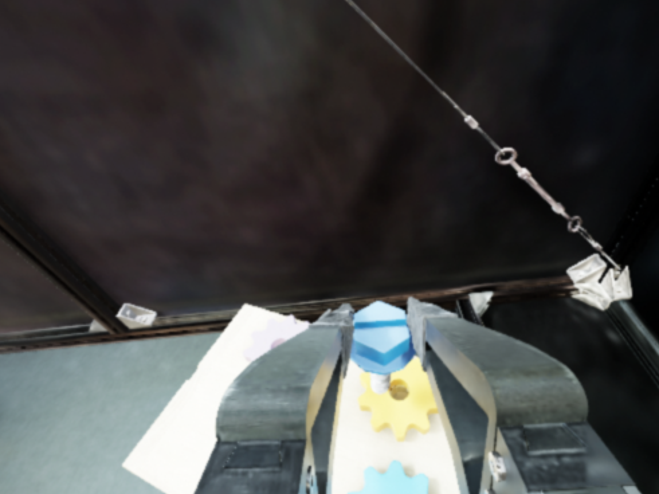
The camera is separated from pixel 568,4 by 19.3cm.
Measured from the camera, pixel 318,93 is 24.2cm away.
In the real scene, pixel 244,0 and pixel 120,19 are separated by 8.3cm, point to point.
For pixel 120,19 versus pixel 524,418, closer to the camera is pixel 524,418.
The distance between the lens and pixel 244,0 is 20.5cm.
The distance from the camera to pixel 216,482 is 6.4cm.
